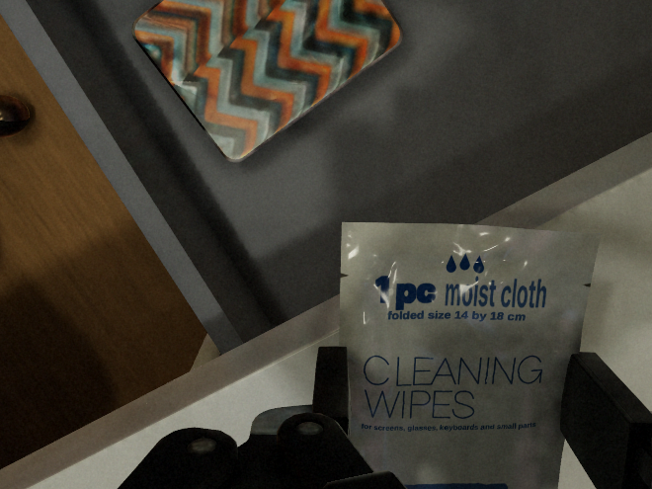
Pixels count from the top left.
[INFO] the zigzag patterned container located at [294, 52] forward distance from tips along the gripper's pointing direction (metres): 0.17
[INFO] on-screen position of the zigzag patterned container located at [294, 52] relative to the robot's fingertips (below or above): above
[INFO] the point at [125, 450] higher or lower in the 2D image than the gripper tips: lower
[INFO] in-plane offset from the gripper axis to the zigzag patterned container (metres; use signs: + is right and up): [-0.05, 0.08]
